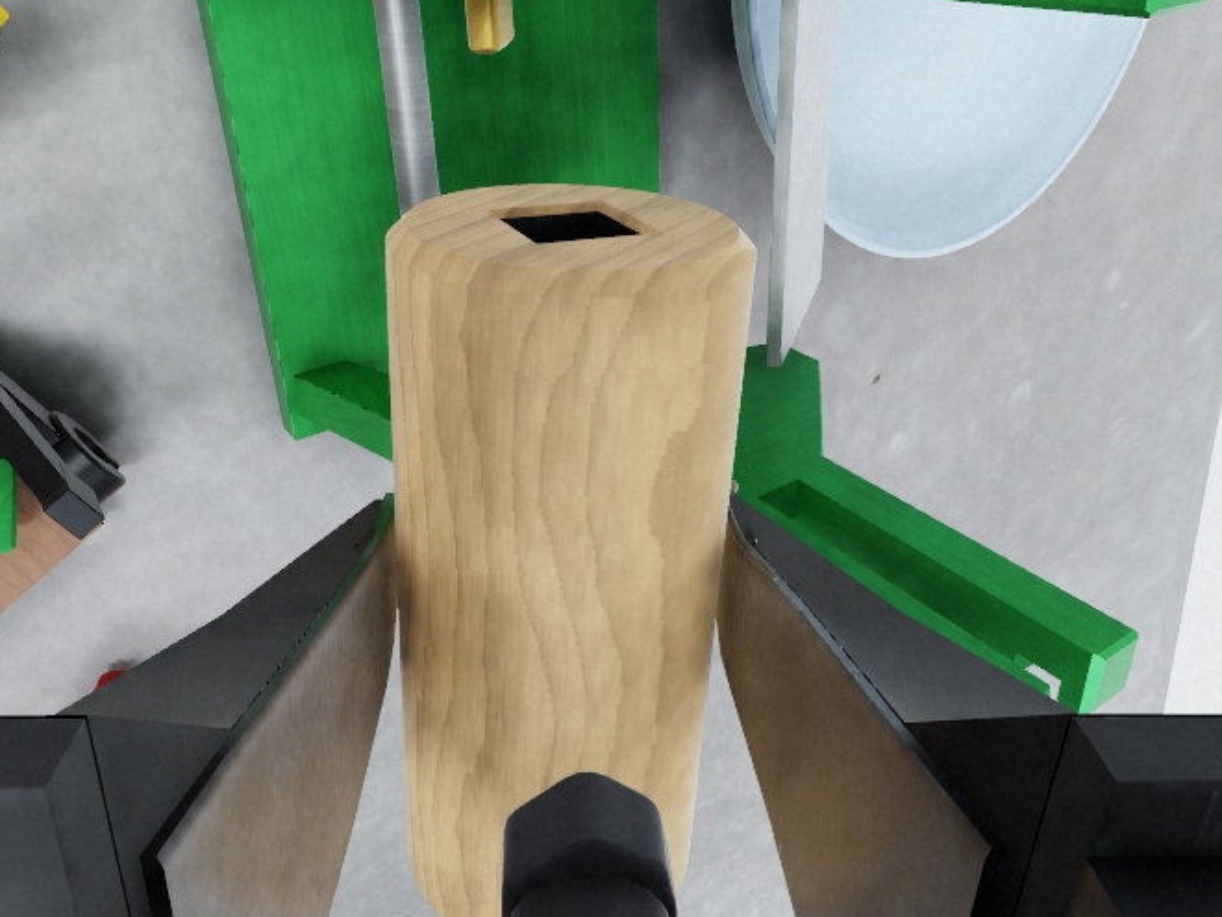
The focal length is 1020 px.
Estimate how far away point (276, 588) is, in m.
0.10
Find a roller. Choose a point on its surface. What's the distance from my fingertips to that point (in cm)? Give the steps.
Where the fingertips would meet: pixel (555, 529), depth ≈ 13.7 cm
Roller: pixel (628, 386), depth ≈ 9.7 cm
Forward = object depth - fingertip depth = 9.7 - 13.7 = -4.0 cm
Right of the fingertips ≈ 0.7 cm
Down from the fingertips ≈ -1.9 cm
Straight-line distance = √(forward² + right² + down²) = √((-4.0)² + 0.7² + (-1.9)²) = 4.5 cm
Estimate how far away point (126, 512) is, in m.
0.25
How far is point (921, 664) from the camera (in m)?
0.09
